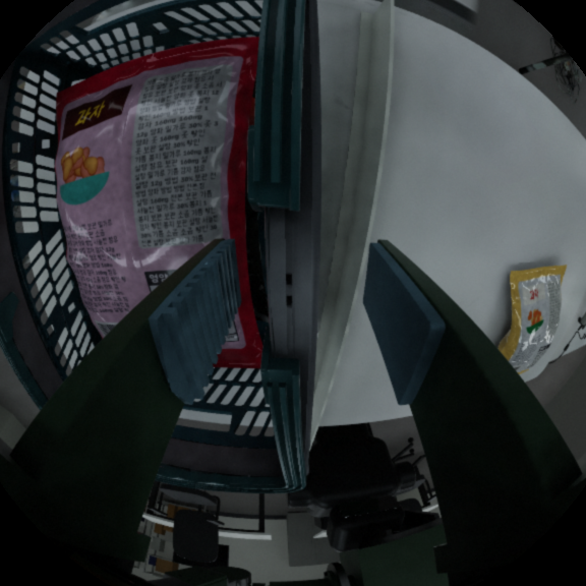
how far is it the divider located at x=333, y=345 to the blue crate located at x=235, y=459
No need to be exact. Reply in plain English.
My estimate is 6 inches.
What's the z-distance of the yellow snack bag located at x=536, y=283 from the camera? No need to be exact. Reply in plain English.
9 inches, roughly.
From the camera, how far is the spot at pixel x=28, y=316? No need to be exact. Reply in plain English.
The camera is 4 inches from the spot at pixel x=28, y=316.
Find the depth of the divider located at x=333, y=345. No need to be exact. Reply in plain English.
10 inches or so.
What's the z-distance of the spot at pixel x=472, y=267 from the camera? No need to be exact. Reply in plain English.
Its depth is about 10 inches.
